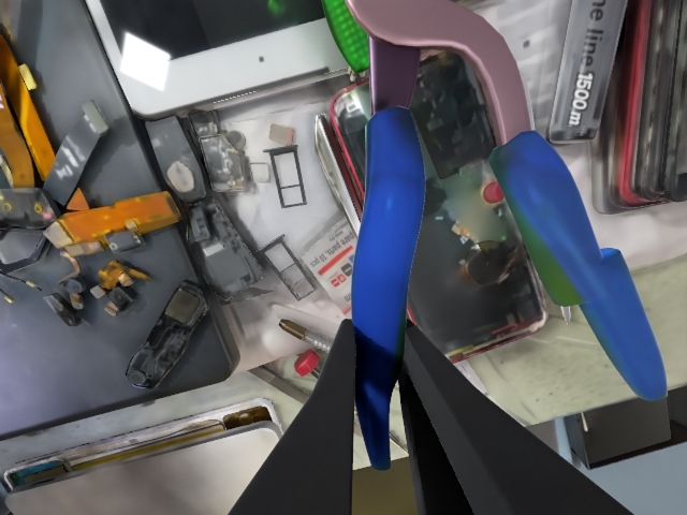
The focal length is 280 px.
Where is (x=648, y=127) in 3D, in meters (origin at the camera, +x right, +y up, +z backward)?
(0.145, 0.062, -0.133)

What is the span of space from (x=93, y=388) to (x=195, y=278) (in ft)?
0.310

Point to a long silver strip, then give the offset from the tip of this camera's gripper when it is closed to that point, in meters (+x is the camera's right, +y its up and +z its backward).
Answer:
(340, 177), offset (-0.011, 0.066, -0.063)

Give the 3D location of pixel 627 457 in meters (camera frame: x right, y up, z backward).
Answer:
(0.575, -0.405, -0.568)

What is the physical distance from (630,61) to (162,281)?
0.259m

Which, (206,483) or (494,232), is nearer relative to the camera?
(494,232)

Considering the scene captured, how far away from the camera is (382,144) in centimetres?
6.6

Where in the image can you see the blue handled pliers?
(391, 37)

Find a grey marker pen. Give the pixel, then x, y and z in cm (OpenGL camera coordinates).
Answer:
[585,44], at (10.8, 9.5, -12.5)

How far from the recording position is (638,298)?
0.078 metres

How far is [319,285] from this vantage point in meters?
0.174

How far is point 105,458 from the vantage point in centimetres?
20.7

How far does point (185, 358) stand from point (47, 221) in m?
0.096

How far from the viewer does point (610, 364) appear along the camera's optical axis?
0.208 m

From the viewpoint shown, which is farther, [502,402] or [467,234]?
[502,402]

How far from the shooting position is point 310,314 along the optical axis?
0.186 metres

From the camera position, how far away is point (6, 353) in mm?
159

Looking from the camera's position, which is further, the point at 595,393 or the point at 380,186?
the point at 595,393

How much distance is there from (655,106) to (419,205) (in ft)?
0.508

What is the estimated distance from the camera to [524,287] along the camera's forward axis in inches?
6.58
